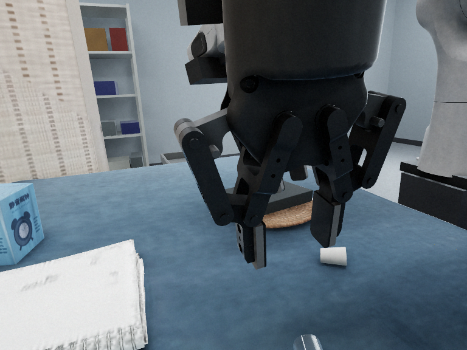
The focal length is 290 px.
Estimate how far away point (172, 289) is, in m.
0.30
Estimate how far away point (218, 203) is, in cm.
15.9
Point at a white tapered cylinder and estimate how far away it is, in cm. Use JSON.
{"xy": [329, 255], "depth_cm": 32.1}
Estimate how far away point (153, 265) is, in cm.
34.2
